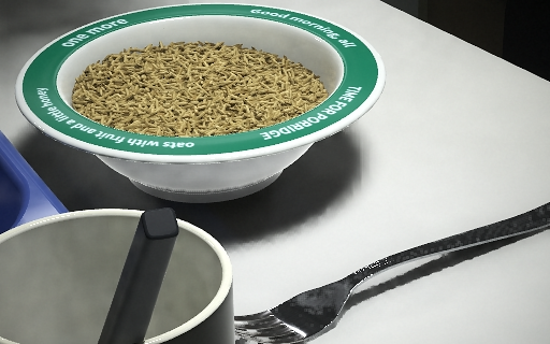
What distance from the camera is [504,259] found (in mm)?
735

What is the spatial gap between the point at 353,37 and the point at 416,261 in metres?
0.137

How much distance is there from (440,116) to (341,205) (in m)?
0.100

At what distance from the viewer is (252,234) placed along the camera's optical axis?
75.9 centimetres

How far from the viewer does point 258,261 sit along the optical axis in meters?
0.739

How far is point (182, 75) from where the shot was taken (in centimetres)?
82.3

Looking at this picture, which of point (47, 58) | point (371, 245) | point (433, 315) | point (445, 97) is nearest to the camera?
point (433, 315)

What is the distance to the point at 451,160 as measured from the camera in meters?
0.814

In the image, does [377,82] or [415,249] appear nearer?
[415,249]

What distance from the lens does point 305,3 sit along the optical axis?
984mm

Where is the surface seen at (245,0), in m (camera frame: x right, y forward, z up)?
(-0.017, 0.991, 0.097)

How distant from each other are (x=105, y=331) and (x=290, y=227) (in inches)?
9.64

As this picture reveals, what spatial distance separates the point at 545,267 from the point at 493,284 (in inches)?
1.02

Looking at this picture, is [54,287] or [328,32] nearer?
[54,287]

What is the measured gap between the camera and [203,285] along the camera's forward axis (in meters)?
0.590

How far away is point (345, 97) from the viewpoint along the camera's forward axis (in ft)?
2.515

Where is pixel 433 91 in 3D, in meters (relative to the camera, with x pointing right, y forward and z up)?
(0.079, 0.879, 0.040)
